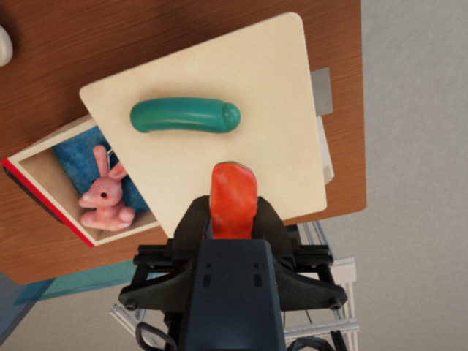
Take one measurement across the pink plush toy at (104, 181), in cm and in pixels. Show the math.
Physical size ≈ 8.3 cm
Endpoints: (101, 145), (108, 229)
Size in pixels = sqrt((108 - 101)^2 + (229 - 145)^2) = 84 px
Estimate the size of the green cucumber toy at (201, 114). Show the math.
Physical size ≈ 6.9 cm
Endpoints: (129, 114), (241, 115)
Size in pixels = sqrt((241 - 129)^2 + (115 - 114)^2) = 112 px
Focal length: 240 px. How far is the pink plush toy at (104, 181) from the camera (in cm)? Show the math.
Depth = focal length * physical size / size in pixels = 240 * 8.3 / 84 = 23.7 cm
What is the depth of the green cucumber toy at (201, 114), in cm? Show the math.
Depth = focal length * physical size / size in pixels = 240 * 6.9 / 112 = 14.8 cm
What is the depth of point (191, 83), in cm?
15.5
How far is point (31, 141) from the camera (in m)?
0.286
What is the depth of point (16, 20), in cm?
22.2
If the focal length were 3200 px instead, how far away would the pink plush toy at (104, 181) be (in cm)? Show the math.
Depth = focal length * physical size / size in pixels = 3200 * 8.3 / 84 = 316.2 cm
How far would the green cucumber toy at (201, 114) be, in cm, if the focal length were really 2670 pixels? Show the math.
Depth = focal length * physical size / size in pixels = 2670 * 6.9 / 112 = 164.5 cm
